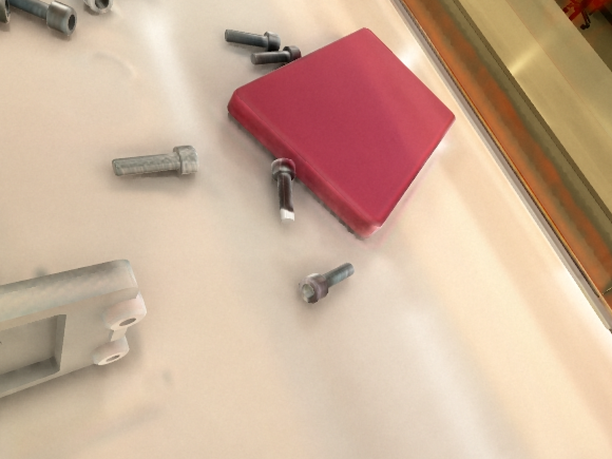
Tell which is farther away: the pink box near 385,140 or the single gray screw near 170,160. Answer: The pink box is farther.
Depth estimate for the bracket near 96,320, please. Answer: Depth: 8.4 centimetres.
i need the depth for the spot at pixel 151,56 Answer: Depth: 17.6 centimetres.
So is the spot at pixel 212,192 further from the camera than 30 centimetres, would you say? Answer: No
